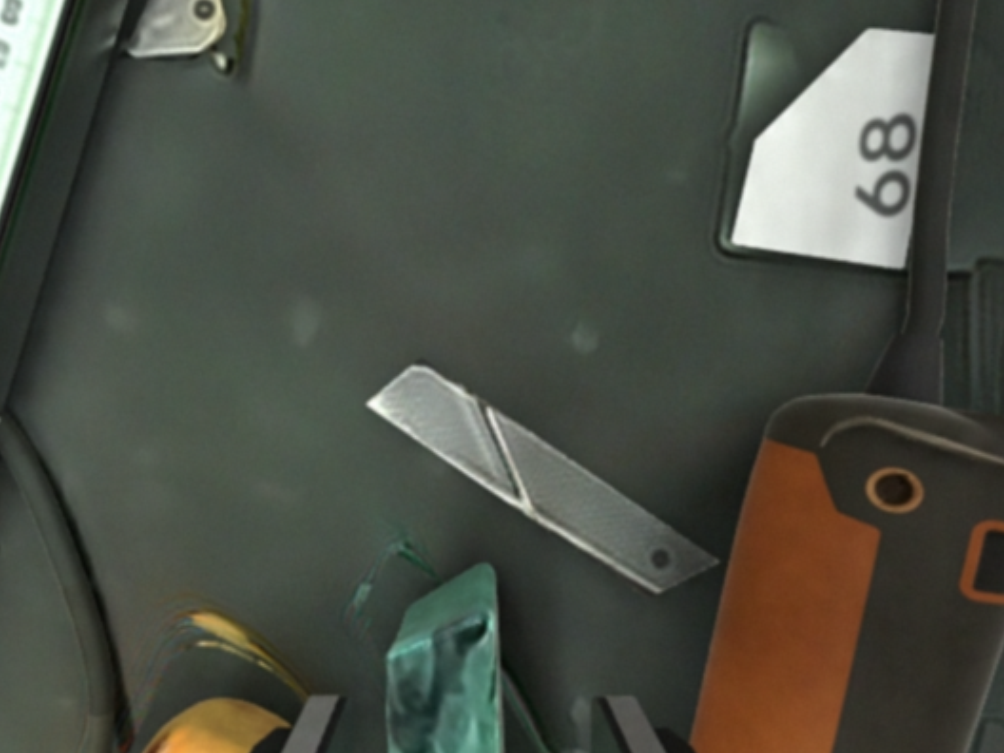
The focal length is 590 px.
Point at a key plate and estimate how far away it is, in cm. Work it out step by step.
Position in the image: (194, 21)
Edges: (146, 7), (218, 39)
Size in pixels = sqrt((218 - 146)^2 + (39 - 7)^2) = 79 px
Physical size: about 2.0 cm
Distance = focal length * physical size / size in pixels = 590 * 2.0 / 79 = 14.9 cm
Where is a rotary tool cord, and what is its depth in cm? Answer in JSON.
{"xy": [947, 78], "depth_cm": 11.2}
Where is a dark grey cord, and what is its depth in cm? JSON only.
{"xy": [97, 672], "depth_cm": 15.7}
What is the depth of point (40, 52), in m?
0.132
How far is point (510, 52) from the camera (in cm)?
14.2
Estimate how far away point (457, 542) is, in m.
0.151
